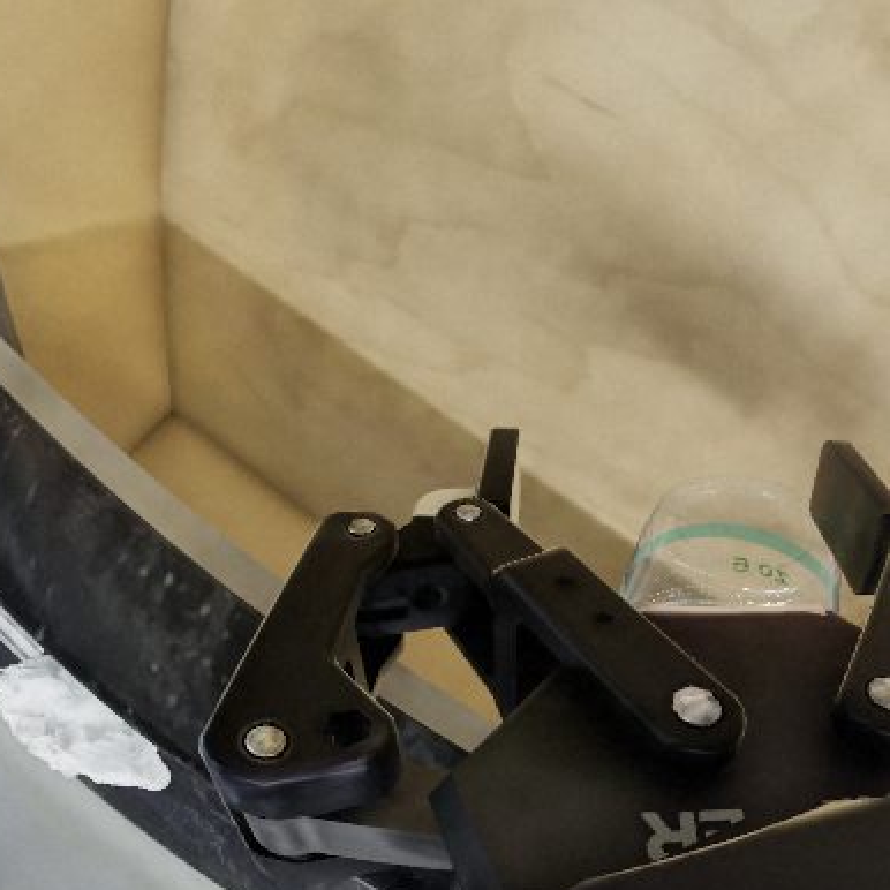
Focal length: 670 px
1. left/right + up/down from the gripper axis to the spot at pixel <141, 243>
left by 0.206 meters, up by 0.047 meters
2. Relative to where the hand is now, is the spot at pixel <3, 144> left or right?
left
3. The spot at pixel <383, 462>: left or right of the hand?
left
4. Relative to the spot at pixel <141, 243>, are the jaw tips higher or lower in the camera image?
lower
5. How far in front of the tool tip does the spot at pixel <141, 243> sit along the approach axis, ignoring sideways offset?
about 0.095 meters
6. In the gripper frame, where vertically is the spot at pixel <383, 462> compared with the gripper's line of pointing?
down by 0.058 meters
